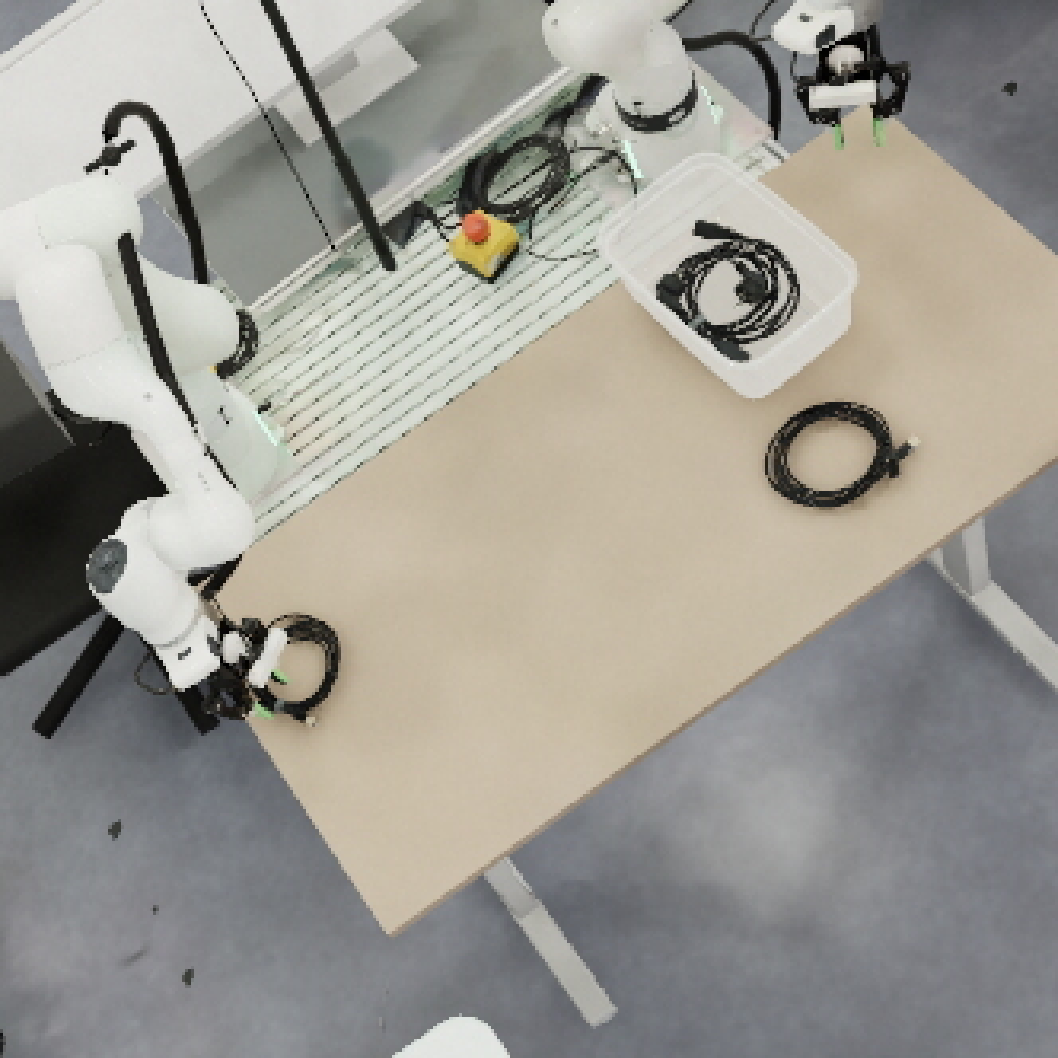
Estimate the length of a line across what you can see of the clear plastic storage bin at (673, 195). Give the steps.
Physical span ~ 33.0 cm
Opposite edges: (650, 185), (818, 353)
Apparent span = sqrt((818 - 650)**2 + (353 - 185)**2) = 238 px
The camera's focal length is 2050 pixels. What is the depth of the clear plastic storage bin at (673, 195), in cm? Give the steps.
Depth = focal length * physical span / apparent span = 2050 * 33.0 / 238 = 284.2 cm
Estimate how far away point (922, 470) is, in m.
2.584
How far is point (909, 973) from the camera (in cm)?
317.7
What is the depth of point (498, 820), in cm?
257.5
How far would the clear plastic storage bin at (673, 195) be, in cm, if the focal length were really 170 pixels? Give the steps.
Depth = focal length * physical span / apparent span = 170 * 33.0 / 238 = 23.6 cm
